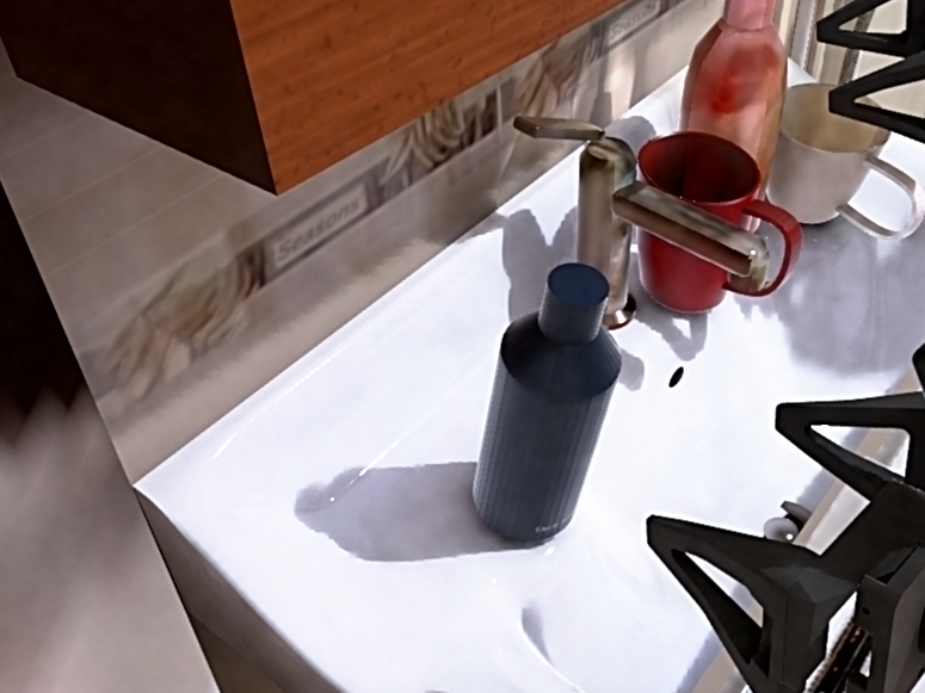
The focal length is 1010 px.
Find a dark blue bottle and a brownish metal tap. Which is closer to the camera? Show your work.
Dark blue bottle: at (523, 458), depth ≈ 49.2 cm
Brownish metal tap: at (615, 212), depth ≈ 60.4 cm
Comparison: 49.2 < 60.4
Closer: dark blue bottle
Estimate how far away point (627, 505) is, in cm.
63.6
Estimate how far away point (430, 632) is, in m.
0.493
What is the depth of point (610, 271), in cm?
64.2
